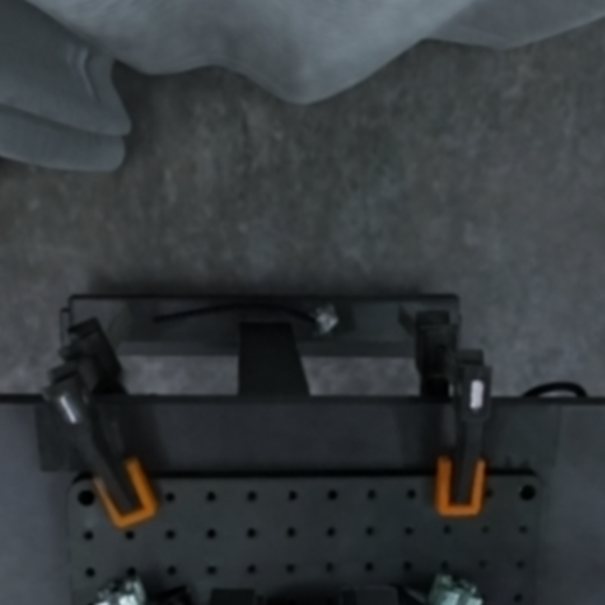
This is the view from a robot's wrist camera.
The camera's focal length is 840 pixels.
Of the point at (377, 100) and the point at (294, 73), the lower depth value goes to the point at (294, 73).
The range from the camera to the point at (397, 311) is 4.2 ft.
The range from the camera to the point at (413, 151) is 4.5 ft.
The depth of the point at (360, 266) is 4.6 ft.
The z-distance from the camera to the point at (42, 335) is 4.5 ft.
